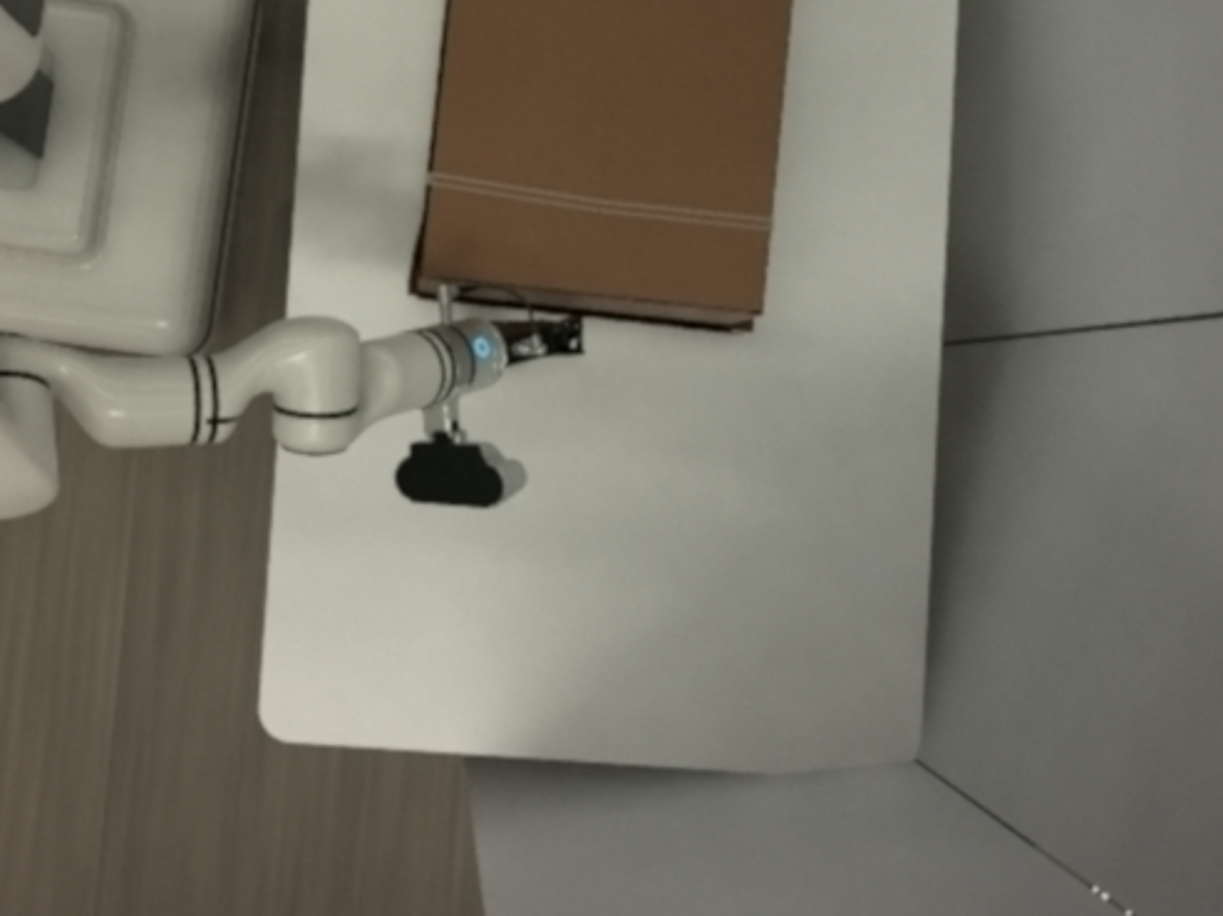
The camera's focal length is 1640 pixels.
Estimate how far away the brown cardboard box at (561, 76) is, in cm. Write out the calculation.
Actual span ~ 28.5 cm
Opposite edges: (439, 63), (783, 100)
Span in pixels = sqrt((783 - 439)**2 + (100 - 63)**2) = 346 px
Distance from the camera = focal length * actual span / span in pixels = 1640 * 28.5 / 346 = 135.1 cm
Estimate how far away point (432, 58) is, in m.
1.500
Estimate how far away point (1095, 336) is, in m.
1.355
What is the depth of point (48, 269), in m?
1.932
